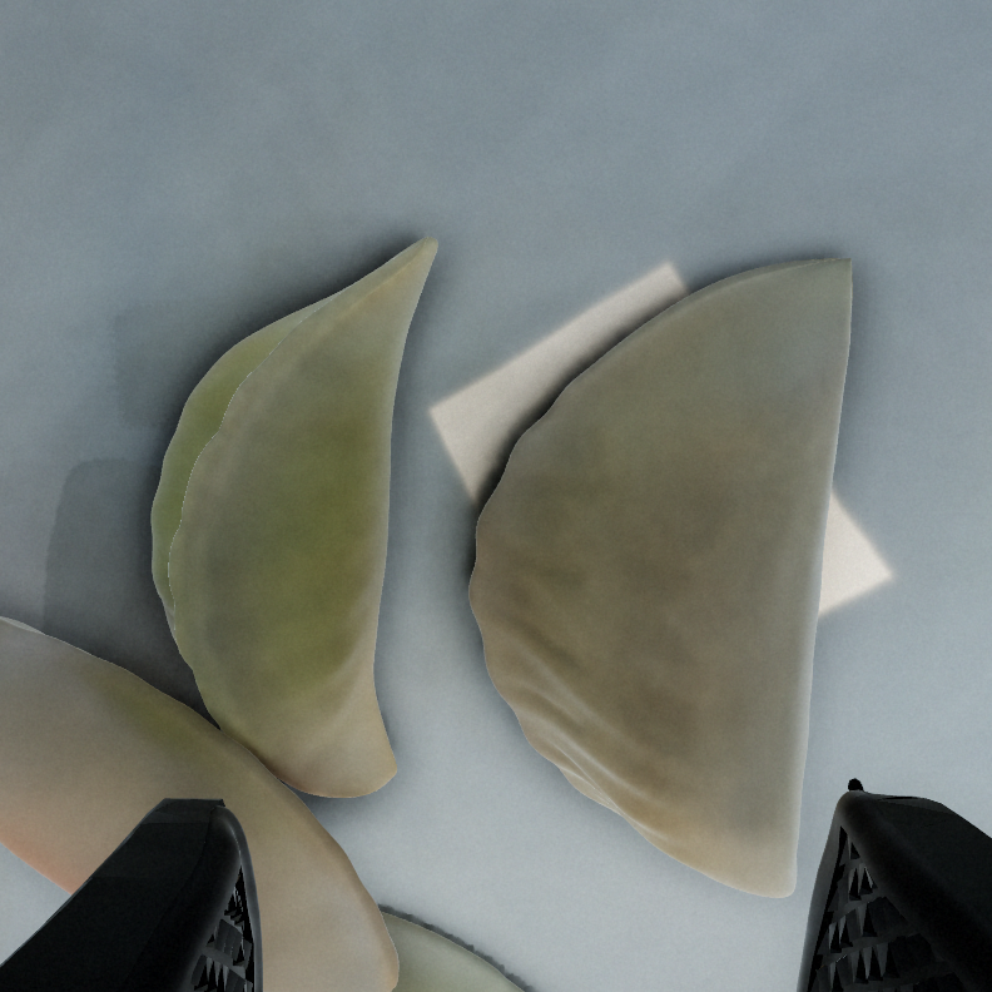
- how far do the fingers have to go forward to get to the green dumpling at 267,541
- 0.024 metres
- Does the hand's line of travel pass the beige dumpling at 717,554 at a distance of 0.05 metres or less? Return a boolean.
- true
- Gripper aimed at the green dumpling at 267,541, within 0.01 metres? Return a boolean.
- false
- Is the gripper lined up with pixel 60,862 to within 0.02 metres? Return a boolean.
- false
- How far in the gripper's pointing direction does the beige dumpling at 717,554 lie beyond the fingertips?
- 0.019 metres
- Estimate how much forward motion is left before the fingertips draw even with pixel 60,862.
- 0.023 metres
